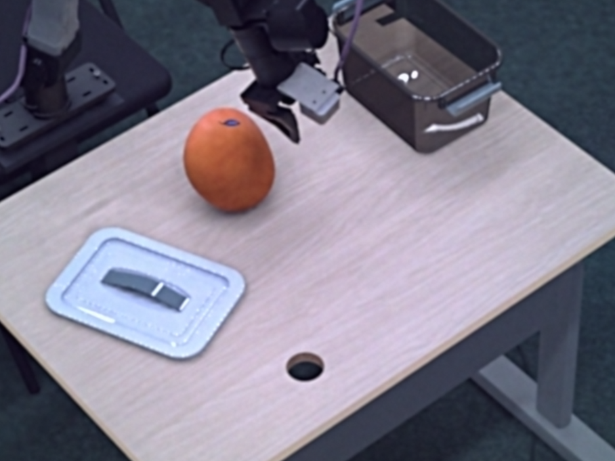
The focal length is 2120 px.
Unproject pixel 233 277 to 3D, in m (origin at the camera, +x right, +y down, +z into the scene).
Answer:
(-0.099, 0.063, 2.838)

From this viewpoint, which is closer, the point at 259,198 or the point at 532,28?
the point at 259,198

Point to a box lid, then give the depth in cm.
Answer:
(157, 325), 278.6 cm

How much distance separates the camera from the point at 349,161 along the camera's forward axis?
299.5 cm

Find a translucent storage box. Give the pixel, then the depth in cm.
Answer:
(430, 107), 291.3 cm

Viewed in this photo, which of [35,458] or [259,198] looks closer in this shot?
[259,198]

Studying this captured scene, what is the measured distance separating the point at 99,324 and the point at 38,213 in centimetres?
23.9

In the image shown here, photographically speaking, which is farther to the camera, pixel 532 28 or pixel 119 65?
pixel 532 28

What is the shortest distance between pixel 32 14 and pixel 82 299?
1.321ft

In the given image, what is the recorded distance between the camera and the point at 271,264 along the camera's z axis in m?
2.86

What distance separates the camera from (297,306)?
2.81 metres

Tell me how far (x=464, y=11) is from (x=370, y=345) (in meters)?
1.49

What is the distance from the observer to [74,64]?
11.107 ft

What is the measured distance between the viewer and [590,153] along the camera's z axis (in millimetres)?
3825

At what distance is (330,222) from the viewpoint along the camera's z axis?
9.558 feet

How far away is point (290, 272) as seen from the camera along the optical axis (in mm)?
2852

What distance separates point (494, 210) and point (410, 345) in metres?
0.27

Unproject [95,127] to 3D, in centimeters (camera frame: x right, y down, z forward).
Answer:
(-33.1, -16.1, 330.5)

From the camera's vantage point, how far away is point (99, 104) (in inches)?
121.85
